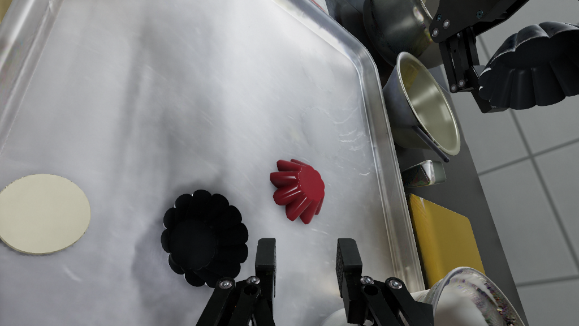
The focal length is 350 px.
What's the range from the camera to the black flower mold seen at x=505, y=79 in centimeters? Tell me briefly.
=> Looks like 22.0 cm.
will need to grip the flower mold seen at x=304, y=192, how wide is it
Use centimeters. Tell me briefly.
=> About 4.8 cm.
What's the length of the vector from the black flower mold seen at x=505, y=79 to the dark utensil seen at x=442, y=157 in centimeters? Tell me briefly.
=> Around 12.5 cm.
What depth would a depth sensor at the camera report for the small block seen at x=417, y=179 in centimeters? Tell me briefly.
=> 48.4 cm from the camera.
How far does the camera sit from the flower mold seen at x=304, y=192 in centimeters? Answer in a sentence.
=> The camera is 30.9 cm from the flower mold seen at x=304, y=192.
